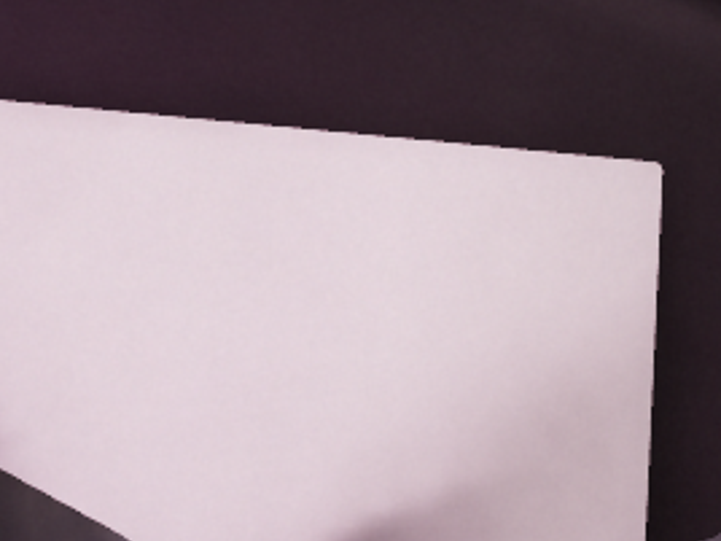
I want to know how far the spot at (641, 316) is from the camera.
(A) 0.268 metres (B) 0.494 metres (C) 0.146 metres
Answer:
(C) 0.146 metres
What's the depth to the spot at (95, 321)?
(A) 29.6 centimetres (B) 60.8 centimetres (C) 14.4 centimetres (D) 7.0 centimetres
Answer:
(C) 14.4 centimetres
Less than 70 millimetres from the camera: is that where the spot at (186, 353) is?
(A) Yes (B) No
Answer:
(B) No
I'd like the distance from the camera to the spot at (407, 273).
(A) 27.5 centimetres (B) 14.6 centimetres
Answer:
(B) 14.6 centimetres
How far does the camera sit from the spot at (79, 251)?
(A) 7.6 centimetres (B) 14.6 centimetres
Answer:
(B) 14.6 centimetres
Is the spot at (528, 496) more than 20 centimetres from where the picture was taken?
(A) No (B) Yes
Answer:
(A) No
